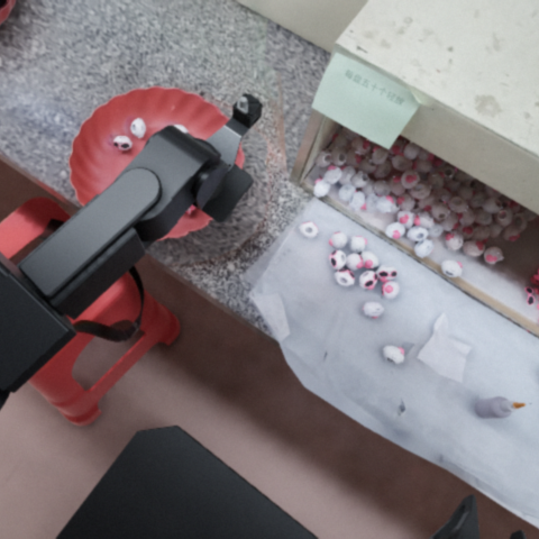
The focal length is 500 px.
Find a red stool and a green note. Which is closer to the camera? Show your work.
Red stool: pixel (156, 316), depth: about 121.3 cm
Green note: pixel (359, 110), depth: about 53.9 cm
Depths: 53.9 < 121.3
Closer to the camera: green note
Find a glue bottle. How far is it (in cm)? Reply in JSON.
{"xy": [491, 411], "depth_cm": 62.1}
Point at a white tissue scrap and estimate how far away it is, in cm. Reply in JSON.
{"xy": [440, 359], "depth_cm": 68.1}
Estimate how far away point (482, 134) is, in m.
0.484
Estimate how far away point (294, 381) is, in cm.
137.4
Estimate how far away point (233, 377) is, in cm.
137.6
